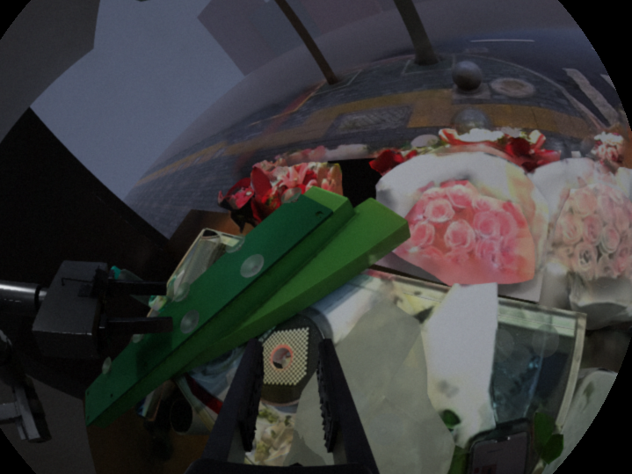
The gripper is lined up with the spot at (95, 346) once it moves 9 inches to the left and 3 inches down.
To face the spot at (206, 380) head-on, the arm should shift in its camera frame down.
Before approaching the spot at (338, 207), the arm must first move 3 inches to the right and 3 inches up.
